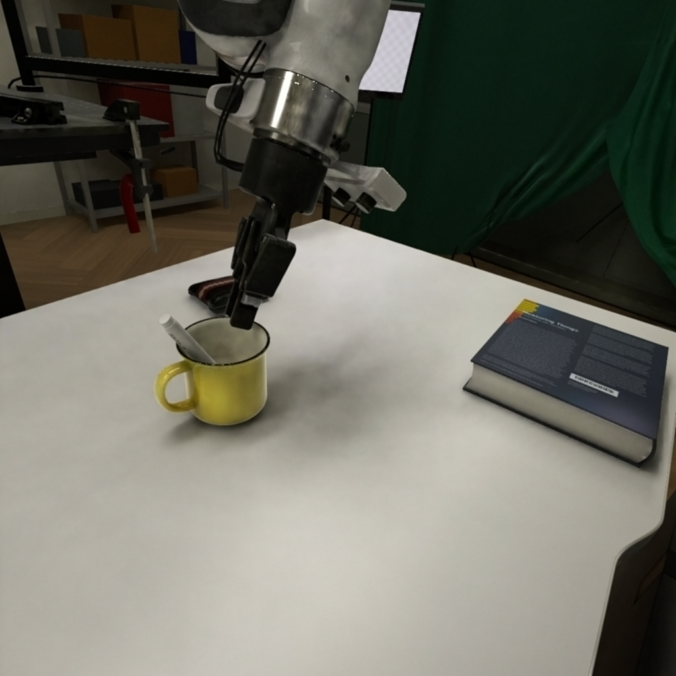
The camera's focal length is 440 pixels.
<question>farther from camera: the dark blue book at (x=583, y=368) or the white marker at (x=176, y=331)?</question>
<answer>the dark blue book</answer>
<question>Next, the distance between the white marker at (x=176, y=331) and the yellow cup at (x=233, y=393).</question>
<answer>85 millimeters</answer>
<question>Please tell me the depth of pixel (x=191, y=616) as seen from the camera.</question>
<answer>317 millimeters</answer>
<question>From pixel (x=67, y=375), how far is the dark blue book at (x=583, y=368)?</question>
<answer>634 millimeters</answer>
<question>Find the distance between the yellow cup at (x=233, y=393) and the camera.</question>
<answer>453 millimeters</answer>
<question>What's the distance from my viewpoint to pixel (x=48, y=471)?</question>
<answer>412 millimeters</answer>
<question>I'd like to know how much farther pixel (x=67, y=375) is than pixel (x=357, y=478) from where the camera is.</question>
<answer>95 millimeters</answer>
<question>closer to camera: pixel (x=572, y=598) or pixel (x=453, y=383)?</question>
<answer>pixel (x=572, y=598)</answer>
